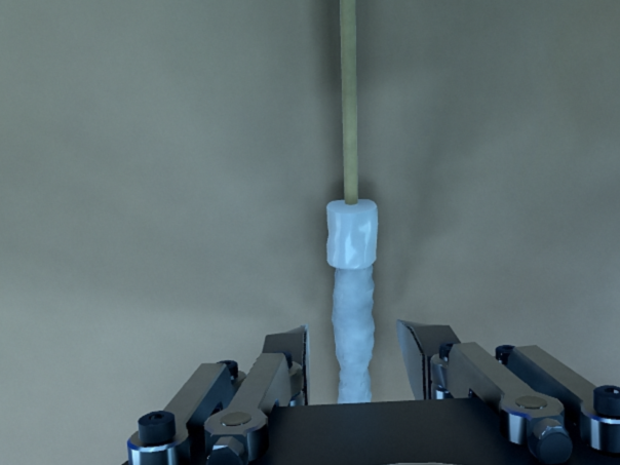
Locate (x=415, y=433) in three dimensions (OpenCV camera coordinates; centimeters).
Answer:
(1.9, 3.7, 12.5)

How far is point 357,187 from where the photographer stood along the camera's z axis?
0.730 feet

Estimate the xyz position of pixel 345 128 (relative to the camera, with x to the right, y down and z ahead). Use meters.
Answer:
(0.011, -0.033, 0.215)

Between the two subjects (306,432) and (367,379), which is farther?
(367,379)

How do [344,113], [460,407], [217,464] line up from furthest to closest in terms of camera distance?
[344,113] > [460,407] > [217,464]

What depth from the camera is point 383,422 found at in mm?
131

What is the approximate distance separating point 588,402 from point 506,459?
1.8 cm

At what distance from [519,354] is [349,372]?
10.3 centimetres

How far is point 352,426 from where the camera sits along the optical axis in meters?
0.13

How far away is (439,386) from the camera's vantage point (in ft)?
0.53

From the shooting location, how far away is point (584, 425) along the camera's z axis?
0.377ft

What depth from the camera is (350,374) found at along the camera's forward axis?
240 mm

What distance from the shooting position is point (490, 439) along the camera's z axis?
0.12m

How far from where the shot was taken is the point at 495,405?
12.9 cm

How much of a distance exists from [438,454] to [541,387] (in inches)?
1.24

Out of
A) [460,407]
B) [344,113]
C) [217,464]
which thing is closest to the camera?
[217,464]

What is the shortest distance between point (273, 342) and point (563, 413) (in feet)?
0.30

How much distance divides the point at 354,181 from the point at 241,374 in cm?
8.2

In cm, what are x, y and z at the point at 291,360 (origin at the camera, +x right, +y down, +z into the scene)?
(-0.4, 3.1, 16.5)

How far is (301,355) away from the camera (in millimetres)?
177

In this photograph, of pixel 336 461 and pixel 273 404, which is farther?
pixel 273 404
